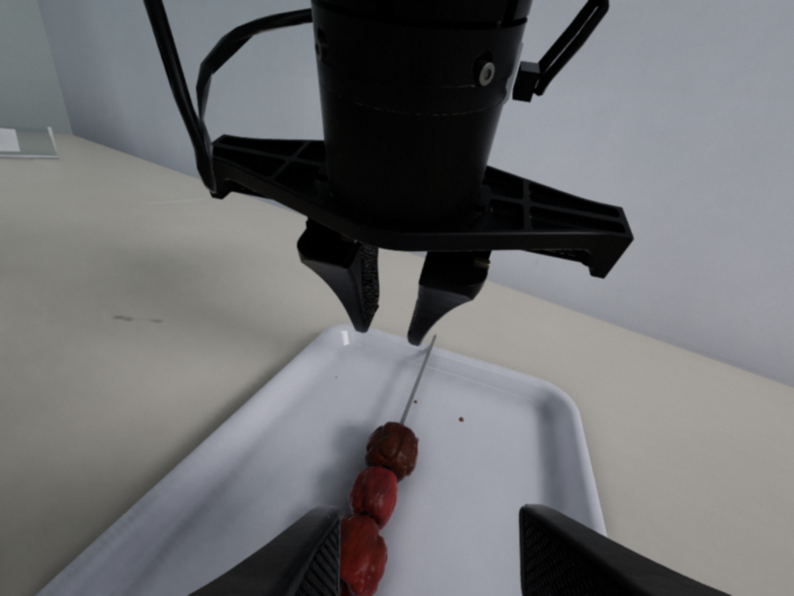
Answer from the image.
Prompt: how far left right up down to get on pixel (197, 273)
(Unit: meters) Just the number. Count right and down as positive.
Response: -0.227, -0.119

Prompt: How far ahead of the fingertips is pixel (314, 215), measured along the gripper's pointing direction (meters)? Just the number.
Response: 0.027

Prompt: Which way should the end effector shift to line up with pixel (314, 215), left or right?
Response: left

